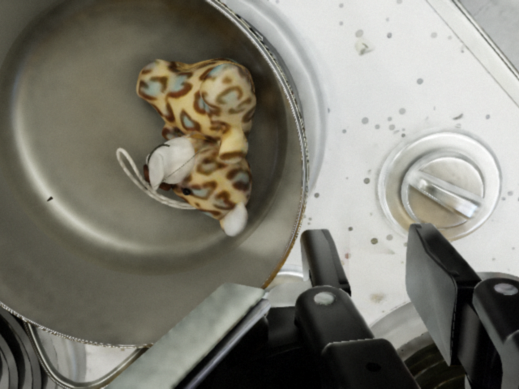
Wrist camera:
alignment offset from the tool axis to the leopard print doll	left by 4.7 centimeters, then up by 0.9 centimeters
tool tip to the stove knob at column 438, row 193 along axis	8.0 centimeters
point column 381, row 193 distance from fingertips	10.4 centimeters
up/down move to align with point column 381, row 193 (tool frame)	down by 1.6 centimeters
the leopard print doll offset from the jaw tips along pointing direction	5.4 centimeters
